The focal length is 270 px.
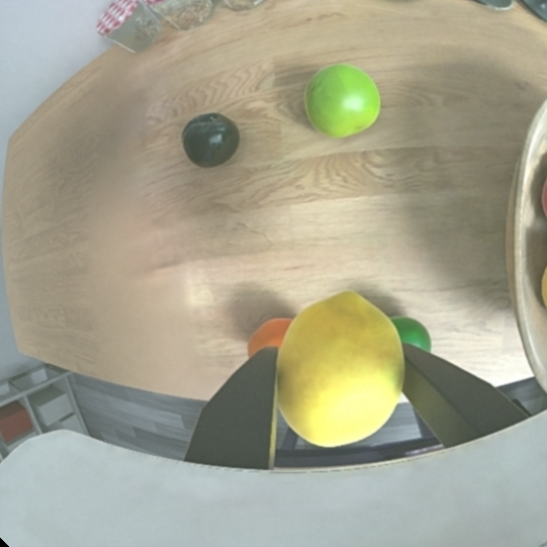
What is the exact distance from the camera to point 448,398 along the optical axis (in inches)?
3.12

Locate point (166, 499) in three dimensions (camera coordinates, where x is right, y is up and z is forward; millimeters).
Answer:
(-22, -45, 38)

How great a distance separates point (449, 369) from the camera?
10.1cm

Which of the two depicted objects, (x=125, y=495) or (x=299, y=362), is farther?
(x=299, y=362)

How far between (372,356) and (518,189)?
16.4cm

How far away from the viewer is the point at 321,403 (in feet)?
0.341

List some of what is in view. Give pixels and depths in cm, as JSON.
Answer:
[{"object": "yellow lemon", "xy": [347, 365], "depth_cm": 10.4}, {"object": "bright green fruit", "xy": [349, 102], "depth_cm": 20.2}]

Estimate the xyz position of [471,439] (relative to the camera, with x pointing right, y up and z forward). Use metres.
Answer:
(0.062, -0.054, 0.060)

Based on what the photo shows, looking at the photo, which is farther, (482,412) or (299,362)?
(299,362)

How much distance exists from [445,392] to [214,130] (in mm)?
281

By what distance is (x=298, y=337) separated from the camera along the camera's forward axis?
0.118 metres

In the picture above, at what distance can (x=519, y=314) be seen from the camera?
0.464ft

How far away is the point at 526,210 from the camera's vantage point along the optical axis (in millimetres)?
190

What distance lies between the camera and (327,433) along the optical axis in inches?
4.35

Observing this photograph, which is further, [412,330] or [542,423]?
[412,330]

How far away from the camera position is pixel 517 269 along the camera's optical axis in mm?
139

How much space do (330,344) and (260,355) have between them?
43 millimetres
